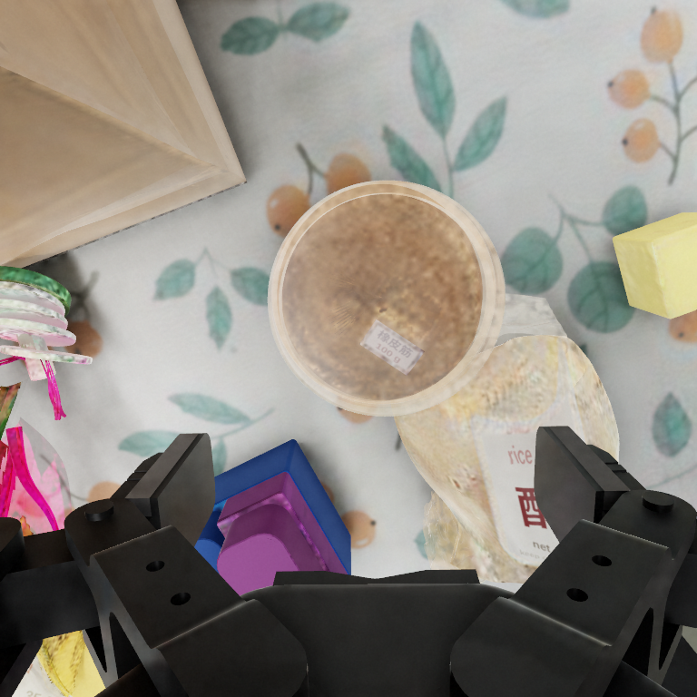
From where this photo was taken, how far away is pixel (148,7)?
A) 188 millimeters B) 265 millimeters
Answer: A)
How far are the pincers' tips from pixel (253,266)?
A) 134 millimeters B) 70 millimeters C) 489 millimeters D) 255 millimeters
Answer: A)
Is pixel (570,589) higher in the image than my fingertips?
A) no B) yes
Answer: A)
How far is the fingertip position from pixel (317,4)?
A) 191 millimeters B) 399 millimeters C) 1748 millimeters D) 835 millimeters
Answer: A)
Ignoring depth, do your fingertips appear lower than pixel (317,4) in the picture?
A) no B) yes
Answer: B)
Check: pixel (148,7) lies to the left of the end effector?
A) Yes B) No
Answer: A)
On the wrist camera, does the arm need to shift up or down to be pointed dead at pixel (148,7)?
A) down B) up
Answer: B)
